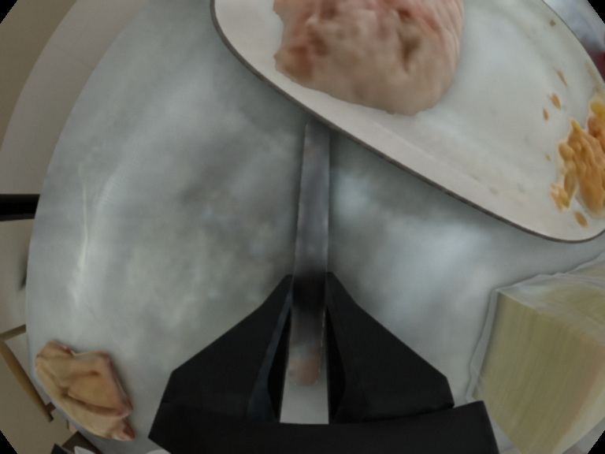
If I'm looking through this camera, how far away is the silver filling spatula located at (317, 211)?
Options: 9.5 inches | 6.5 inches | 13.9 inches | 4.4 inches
4.4 inches
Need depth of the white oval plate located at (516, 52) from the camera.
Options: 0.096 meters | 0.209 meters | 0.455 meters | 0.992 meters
0.096 meters
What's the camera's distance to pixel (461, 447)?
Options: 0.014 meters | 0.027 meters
0.027 meters
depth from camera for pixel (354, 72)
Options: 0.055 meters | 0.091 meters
0.091 meters
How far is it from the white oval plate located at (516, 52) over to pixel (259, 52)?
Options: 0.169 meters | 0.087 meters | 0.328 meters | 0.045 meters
0.169 meters
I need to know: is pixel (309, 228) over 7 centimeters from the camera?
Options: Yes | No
Yes
